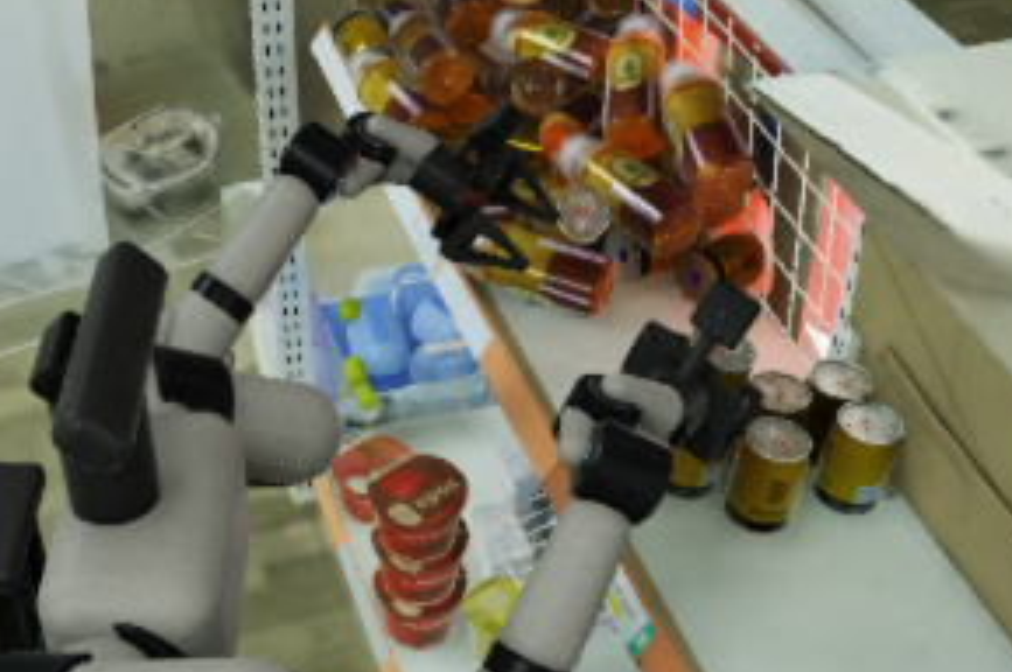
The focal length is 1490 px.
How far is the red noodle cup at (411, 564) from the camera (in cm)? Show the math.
True size ≈ 12.2 cm
Edge pixels: (378, 566), (462, 562)
Size in pixels = √((462 − 378)² + (566 − 562)²) = 84 px
Distance = focal length × true size ÷ size in pixels = 1490 × 12.2 ÷ 84 = 216.4 cm
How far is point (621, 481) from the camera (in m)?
1.06
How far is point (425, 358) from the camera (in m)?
2.62
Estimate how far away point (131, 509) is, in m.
0.95
